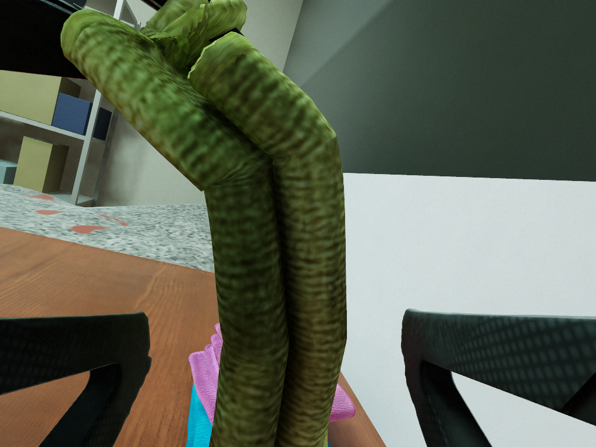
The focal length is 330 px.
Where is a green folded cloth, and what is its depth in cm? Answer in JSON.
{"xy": [282, 314], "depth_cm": 6.4}
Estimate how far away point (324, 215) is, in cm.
5.8
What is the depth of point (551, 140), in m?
0.311
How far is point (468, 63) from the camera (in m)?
0.457
